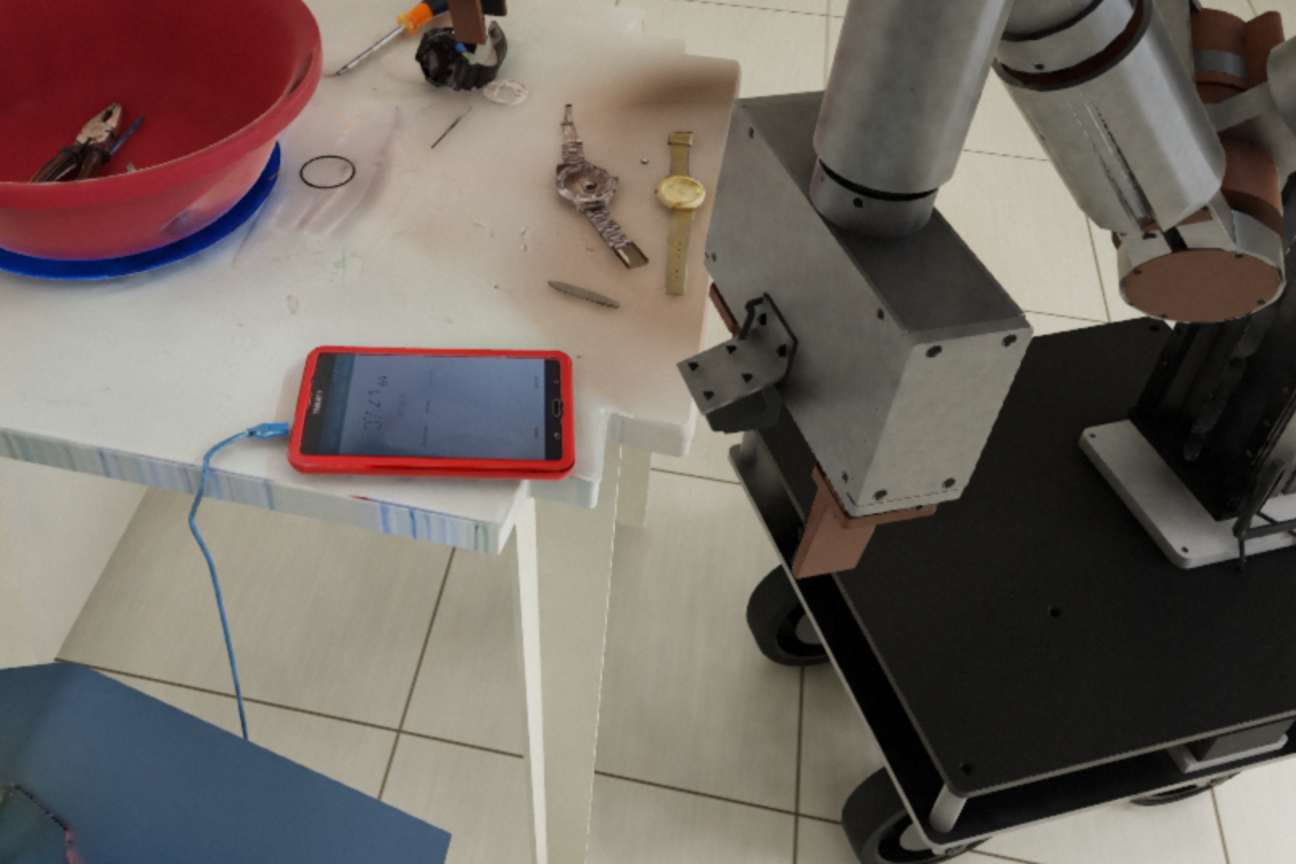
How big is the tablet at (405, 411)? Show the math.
True span ≈ 18.5 cm
Opposite edges: (296, 409), (574, 416)
Apparent span = √((574 - 296)² + (416 - 409)²) = 278 px
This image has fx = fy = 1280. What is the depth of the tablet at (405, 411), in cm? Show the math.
Distance from the camera = focal length × true span / apparent span = 1280 × 18.5 / 278 = 85.2 cm
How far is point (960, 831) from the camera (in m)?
1.101
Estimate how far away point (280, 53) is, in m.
1.051
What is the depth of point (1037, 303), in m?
2.050
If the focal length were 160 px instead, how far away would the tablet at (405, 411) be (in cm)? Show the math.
Distance from the camera = focal length × true span / apparent span = 160 × 18.5 / 278 = 10.6 cm
